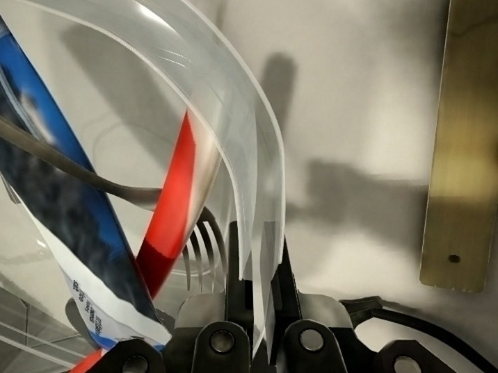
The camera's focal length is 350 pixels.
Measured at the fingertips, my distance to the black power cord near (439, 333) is 122 mm.
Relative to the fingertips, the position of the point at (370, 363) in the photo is lower.
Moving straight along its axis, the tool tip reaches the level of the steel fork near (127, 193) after 15 mm.
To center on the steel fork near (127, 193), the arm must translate left.
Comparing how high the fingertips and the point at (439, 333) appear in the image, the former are higher.
